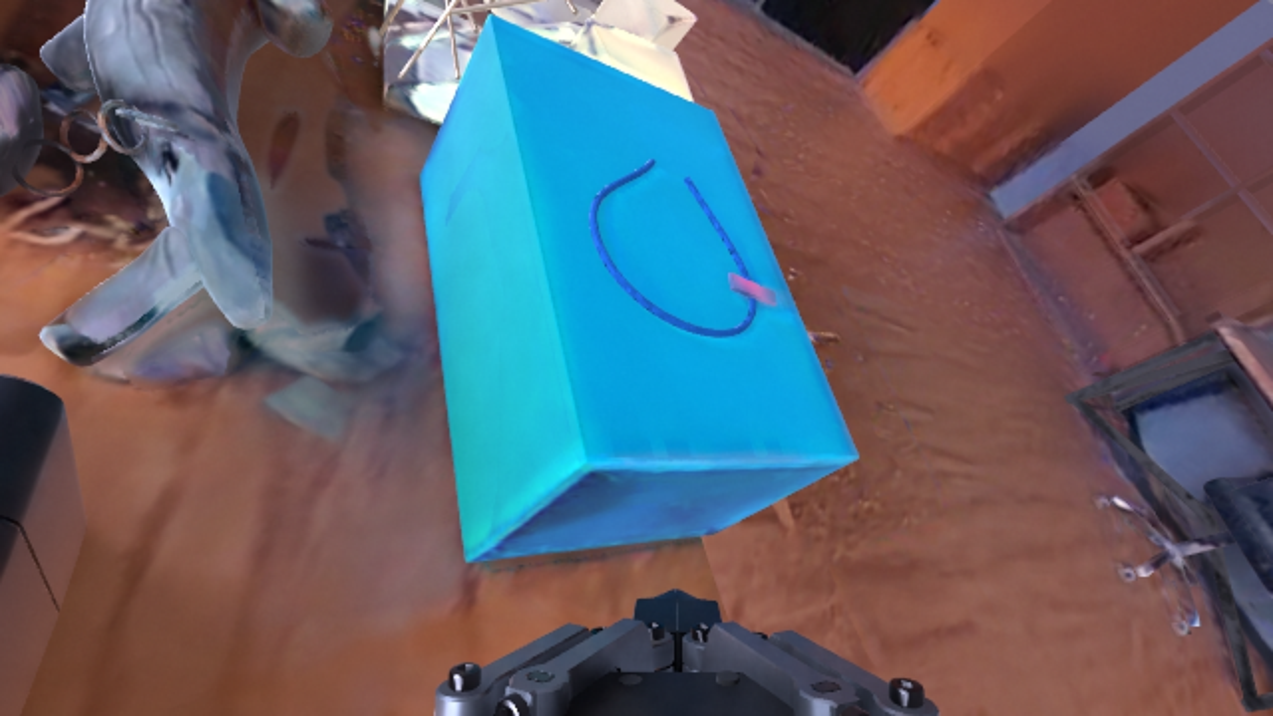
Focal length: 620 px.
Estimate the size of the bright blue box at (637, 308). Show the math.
Physical size ≈ 36.4 cm
Edges: (609, 65), (665, 540)
Apparent size = √((665 - 609)² + (540 - 65)²) = 478 px
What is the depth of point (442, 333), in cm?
46.9
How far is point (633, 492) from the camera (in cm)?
35.6
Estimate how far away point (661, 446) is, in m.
0.33
